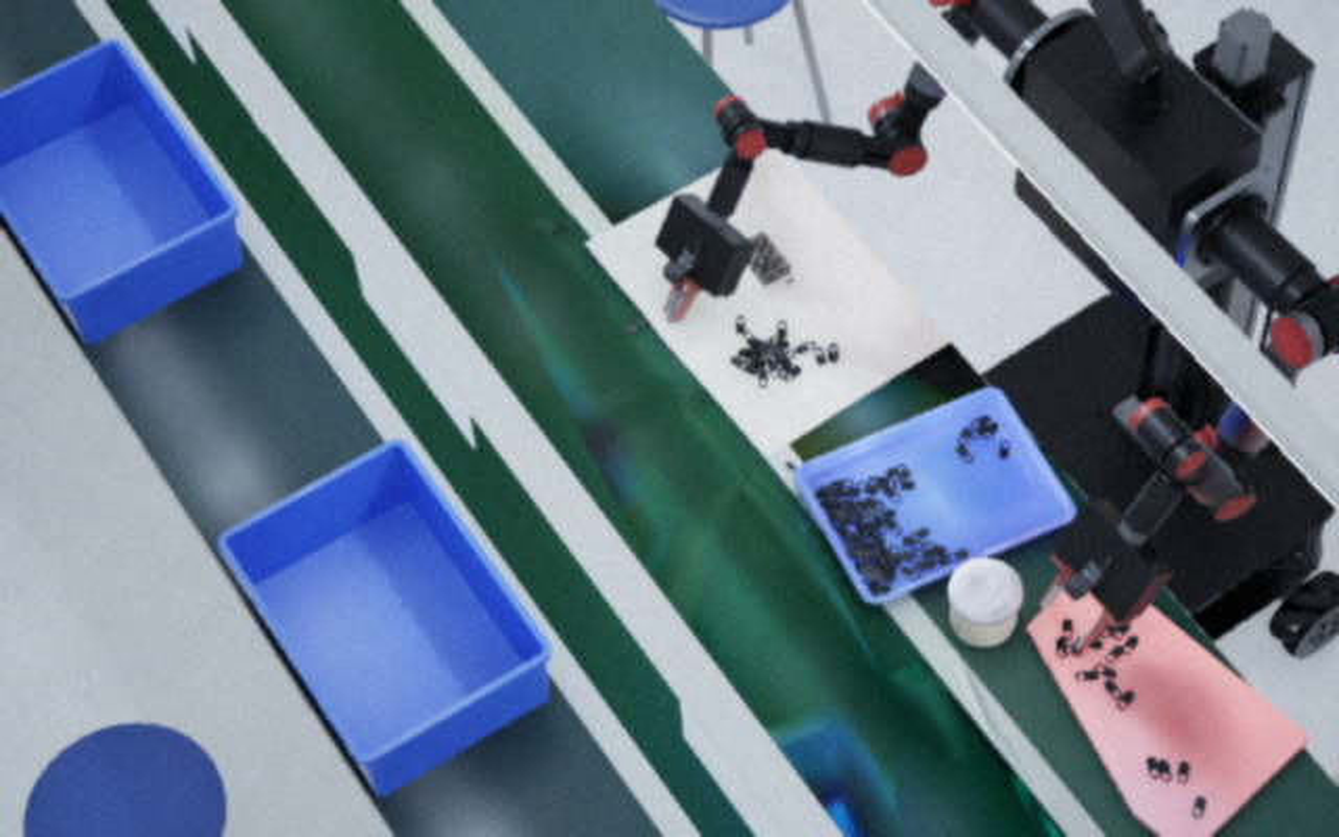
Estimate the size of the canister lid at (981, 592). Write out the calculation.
Physical size ~ 10.2 cm
Edge pixels: (948, 592), (1023, 592)
Size in pixels = 1023 - 948 = 75 px
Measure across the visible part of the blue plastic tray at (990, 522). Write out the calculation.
Physical size ~ 33.2 cm
Edge pixels: (828, 539), (1037, 449)
Size in pixels = sqrt((1037 - 828)**2 + (539 - 449)**2) = 228 px
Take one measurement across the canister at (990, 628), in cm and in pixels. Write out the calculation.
Physical size ~ 8.3 cm
Edge pixels: (952, 624), (1012, 631)
Size in pixels = sqrt((1012 - 952)**2 + (631 - 624)**2) = 60 px
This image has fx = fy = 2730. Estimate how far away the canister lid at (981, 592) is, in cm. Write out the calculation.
Distance = focal length * physical size / size in pixels = 2730 * 10.2 / 75 = 371.3 cm
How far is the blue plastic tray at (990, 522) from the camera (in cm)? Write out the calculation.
Distance = focal length * physical size / size in pixels = 2730 * 33.2 / 228 = 397.5 cm
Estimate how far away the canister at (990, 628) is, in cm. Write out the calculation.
Distance = focal length * physical size / size in pixels = 2730 * 8.3 / 60 = 377.7 cm
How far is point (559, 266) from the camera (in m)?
4.168
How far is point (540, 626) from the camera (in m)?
3.822
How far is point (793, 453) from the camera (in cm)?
395.9
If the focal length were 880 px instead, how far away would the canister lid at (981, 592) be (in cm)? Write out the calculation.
Distance = focal length * physical size / size in pixels = 880 * 10.2 / 75 = 119.7 cm
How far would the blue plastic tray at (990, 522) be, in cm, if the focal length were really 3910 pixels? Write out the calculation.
Distance = focal length * physical size / size in pixels = 3910 * 33.2 / 228 = 569.4 cm
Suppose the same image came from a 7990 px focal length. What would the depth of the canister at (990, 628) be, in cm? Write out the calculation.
Distance = focal length * physical size / size in pixels = 7990 * 8.3 / 60 = 1105.3 cm
